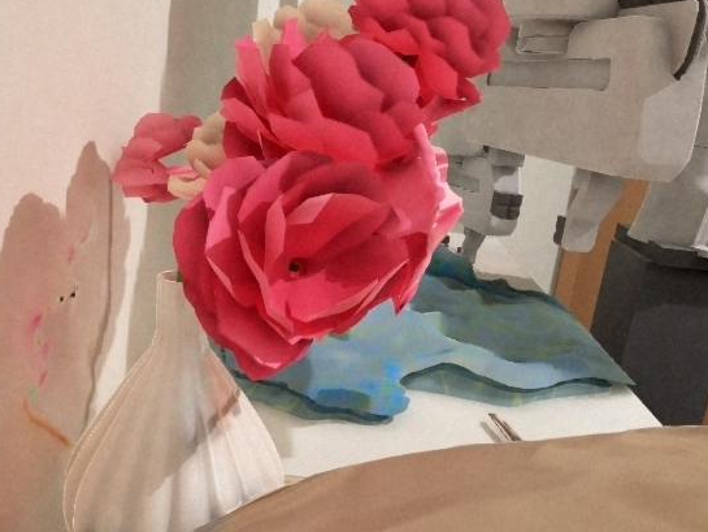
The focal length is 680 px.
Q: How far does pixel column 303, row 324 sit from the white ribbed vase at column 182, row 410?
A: about 0.088 metres
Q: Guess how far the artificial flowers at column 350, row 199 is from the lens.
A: about 0.154 metres
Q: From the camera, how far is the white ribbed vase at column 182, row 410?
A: about 0.229 metres
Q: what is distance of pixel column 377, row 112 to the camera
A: about 0.192 metres
